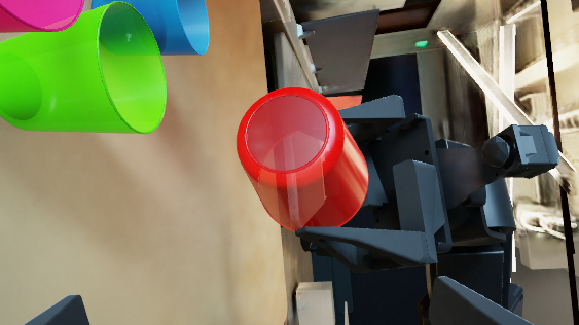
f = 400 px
Query: Should the end effector go left or right so it's aligned with the green plastic cup at pixel (71, 88)?
Result: left
Query: I need to line up with the red plastic cup at pixel (303, 163). How far sideways, in centimeters?
Result: right: 2 cm
Query: Is the gripper going to be short of the green plastic cup at pixel (71, 88) even after moving 30 cm in the direction it points?
Result: no
Query: By how much, and which way, is the spot at pixel (45, 194) off to the side of the gripper, in centimeters?
Result: left: 14 cm
Query: With 4 cm more along my pointing direction, would I still be short of the red plastic cup at pixel (303, 163)?
Result: yes
